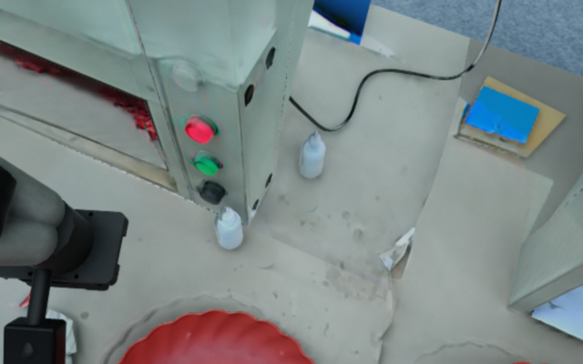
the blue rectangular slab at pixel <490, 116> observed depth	731 millimeters
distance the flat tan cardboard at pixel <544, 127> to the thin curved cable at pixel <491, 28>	263 millimeters
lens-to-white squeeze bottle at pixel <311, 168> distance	661 millimeters
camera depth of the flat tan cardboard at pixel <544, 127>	735 millimeters
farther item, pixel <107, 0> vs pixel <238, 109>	pixel <238, 109>
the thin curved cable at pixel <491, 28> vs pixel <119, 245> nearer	pixel <119, 245>
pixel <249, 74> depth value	411 millimeters
